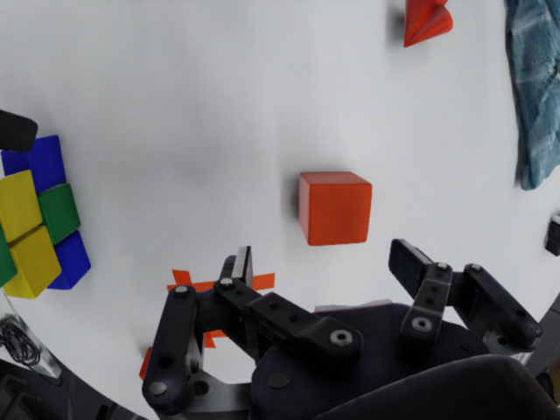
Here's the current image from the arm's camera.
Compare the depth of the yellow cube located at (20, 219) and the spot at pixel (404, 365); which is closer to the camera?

The spot at pixel (404, 365).

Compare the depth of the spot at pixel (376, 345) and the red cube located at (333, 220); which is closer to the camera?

The spot at pixel (376, 345).

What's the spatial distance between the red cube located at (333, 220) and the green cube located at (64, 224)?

25.2 centimeters.

